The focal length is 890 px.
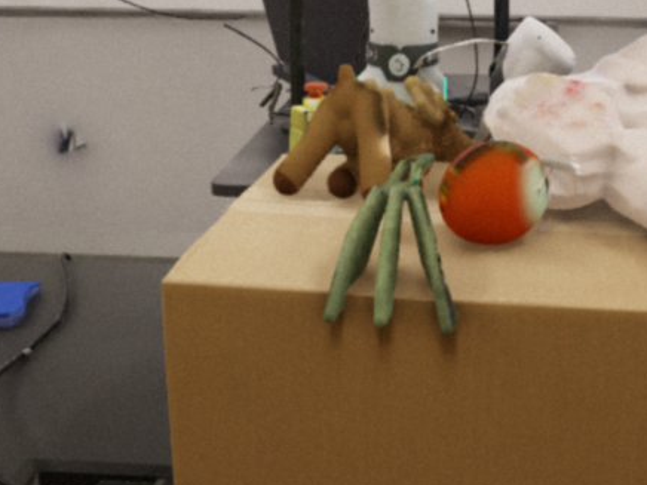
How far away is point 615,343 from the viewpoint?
0.530m

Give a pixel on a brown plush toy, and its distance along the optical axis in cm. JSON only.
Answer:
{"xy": [365, 125], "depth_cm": 72.5}

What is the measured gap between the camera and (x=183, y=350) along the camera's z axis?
1.922ft

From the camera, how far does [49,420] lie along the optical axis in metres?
0.928

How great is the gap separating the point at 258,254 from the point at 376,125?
172 millimetres

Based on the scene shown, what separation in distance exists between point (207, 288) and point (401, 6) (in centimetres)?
91.6

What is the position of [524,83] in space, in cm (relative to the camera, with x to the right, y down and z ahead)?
(16.1, -12.8, 71.1)

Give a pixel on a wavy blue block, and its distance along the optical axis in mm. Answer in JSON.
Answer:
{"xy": [2, 306], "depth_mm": 1157}

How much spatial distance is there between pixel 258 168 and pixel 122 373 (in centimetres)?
51.0

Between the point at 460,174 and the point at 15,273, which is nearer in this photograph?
the point at 460,174

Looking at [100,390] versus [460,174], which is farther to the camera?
[100,390]

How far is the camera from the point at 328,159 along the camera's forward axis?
87.6cm

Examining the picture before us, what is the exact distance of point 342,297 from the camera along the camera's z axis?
1.781 feet

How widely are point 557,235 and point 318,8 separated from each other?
55.55 inches

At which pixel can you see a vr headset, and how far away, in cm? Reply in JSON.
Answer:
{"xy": [539, 43], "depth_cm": 127.6}

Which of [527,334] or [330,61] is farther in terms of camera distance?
[330,61]

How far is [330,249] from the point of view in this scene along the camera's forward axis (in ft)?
2.046

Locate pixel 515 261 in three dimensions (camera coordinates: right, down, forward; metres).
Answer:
(0.130, 0.013, 0.600)

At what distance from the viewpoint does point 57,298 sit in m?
1.233

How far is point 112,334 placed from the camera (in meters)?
1.123

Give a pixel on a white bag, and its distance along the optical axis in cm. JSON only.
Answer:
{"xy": [628, 119], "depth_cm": 69.9}
